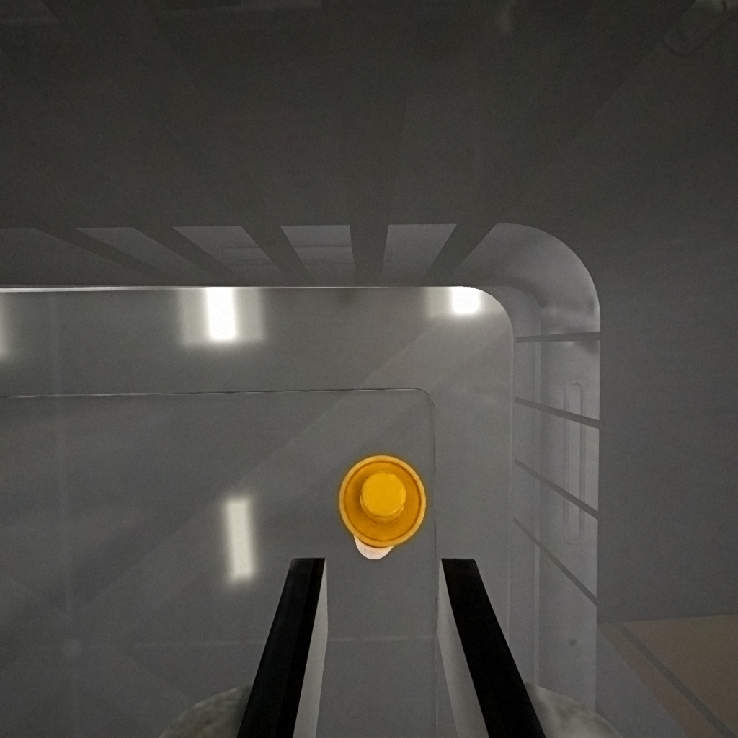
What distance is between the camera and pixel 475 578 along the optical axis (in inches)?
2.75

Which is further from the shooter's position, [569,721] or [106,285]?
[106,285]

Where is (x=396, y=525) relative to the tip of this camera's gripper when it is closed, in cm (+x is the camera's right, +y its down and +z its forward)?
(0.3, -1.9, -0.7)

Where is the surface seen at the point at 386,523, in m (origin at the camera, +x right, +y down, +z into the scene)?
(0.004, 0.032, 0.072)

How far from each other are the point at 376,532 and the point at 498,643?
0.03 m

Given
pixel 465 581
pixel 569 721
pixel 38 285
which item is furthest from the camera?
pixel 38 285

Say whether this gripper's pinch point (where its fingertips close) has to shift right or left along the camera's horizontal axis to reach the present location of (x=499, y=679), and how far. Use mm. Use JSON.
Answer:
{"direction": "right", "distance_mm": 16}

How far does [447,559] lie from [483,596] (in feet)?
0.03

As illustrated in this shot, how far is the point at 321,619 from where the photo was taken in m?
0.07

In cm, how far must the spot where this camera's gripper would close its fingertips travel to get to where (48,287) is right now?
21.9

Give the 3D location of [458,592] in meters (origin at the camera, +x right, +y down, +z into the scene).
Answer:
(0.017, 0.043, 0.066)

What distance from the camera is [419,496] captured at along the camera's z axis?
0.07 metres

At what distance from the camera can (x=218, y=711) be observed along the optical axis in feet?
0.17

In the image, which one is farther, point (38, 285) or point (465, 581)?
point (38, 285)

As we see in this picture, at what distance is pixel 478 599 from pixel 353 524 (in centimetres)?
2.7

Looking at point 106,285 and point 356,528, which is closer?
point 356,528

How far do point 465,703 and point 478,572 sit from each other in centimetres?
2.1

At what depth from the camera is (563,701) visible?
2.03 inches

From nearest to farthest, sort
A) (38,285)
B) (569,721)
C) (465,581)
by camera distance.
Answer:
(569,721) < (465,581) < (38,285)

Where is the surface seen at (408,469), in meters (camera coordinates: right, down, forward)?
(0.009, 0.022, 0.076)

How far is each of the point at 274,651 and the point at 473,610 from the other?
0.04 metres

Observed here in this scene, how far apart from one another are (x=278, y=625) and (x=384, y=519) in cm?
2.5

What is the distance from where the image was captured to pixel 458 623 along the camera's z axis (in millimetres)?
60

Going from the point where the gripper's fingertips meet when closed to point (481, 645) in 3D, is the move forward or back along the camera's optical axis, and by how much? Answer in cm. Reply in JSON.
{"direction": "back", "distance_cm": 2.2}

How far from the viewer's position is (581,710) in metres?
0.05

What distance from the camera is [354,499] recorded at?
0.245 feet

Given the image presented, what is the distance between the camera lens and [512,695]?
0.162 ft
